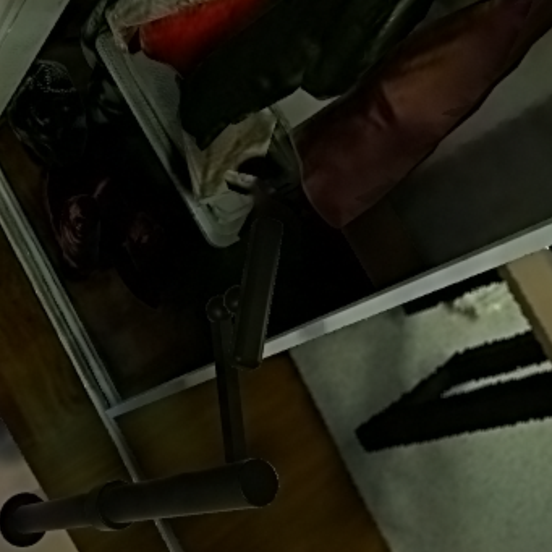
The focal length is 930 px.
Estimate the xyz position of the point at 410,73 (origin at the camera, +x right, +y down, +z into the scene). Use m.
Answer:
(0.206, -0.312, 1.423)

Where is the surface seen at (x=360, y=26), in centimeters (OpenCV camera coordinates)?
(12.9, -38.0, 139.4)

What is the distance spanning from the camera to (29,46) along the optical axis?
197.1 centimetres

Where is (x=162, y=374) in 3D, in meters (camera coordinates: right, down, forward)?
(-0.302, 0.256, 2.485)

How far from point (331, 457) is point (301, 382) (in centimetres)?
14.1

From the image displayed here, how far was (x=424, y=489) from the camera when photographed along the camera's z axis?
4.974ft

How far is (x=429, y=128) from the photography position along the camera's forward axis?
4.830 ft

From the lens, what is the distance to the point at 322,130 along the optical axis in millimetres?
1696

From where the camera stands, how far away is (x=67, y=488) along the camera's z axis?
7.493 ft

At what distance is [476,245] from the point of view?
7.085 ft

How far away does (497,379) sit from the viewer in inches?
50.82

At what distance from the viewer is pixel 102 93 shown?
2.373 meters

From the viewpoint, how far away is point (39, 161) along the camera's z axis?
2461 millimetres

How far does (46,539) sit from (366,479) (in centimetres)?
57.0

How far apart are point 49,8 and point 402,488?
1.133m
